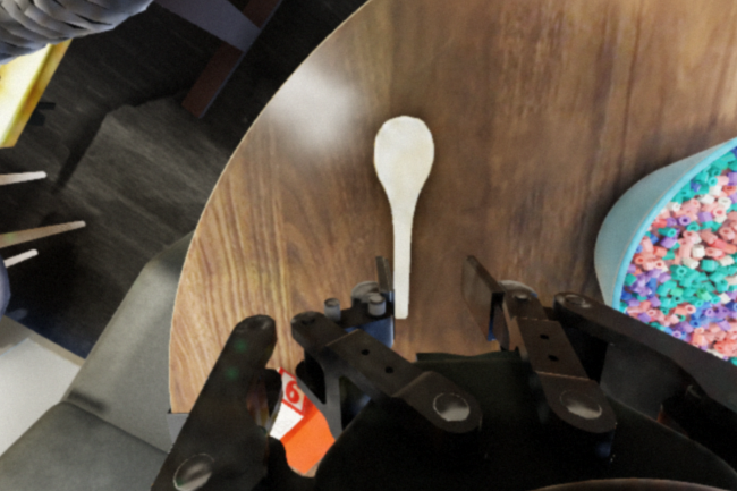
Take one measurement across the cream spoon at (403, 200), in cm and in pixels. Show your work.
Real size ~ 14.4 cm
Edge pixels: (403, 115), (403, 318)
Size in pixels = 318 - 115 = 203 px
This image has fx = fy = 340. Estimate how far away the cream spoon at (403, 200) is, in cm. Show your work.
Depth = focal length * real size / size in pixels = 340 * 14.4 / 203 = 24.1 cm
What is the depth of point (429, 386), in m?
0.076
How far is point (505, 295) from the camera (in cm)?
12.7
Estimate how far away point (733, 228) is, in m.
0.190
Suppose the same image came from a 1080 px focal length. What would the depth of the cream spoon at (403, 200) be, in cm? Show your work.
Depth = focal length * real size / size in pixels = 1080 * 14.4 / 203 = 76.6 cm
